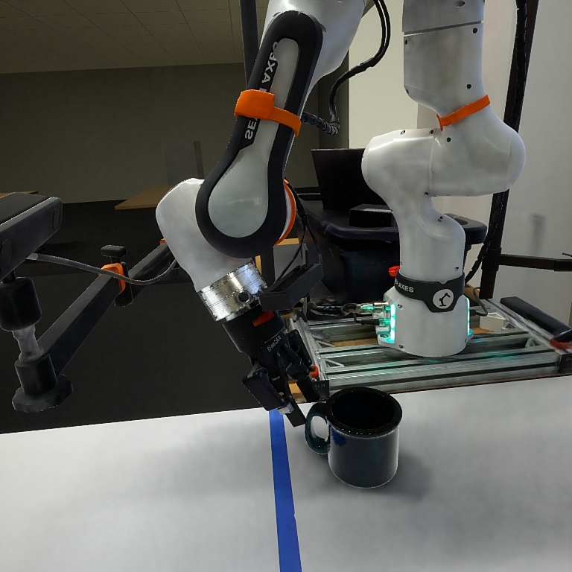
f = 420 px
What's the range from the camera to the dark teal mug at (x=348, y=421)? Approx. 61.3 centimeters
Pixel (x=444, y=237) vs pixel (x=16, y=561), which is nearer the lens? Pixel (x=16, y=561)
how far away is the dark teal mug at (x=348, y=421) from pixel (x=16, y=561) Approx. 44.0 centimeters
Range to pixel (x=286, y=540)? Approx. 48.4 centimeters
